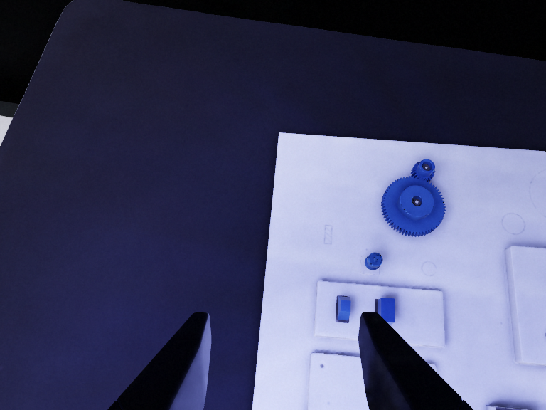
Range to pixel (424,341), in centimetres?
That's 40.1 cm.

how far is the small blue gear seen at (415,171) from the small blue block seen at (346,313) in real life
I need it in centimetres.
About 16.5 cm apart.

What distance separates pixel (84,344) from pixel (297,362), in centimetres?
Around 20.0 cm, point to point.

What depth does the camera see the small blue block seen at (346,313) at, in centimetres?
Roughly 39.7 cm from the viewpoint.

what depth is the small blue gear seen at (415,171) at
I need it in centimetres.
About 45.7 cm from the camera.

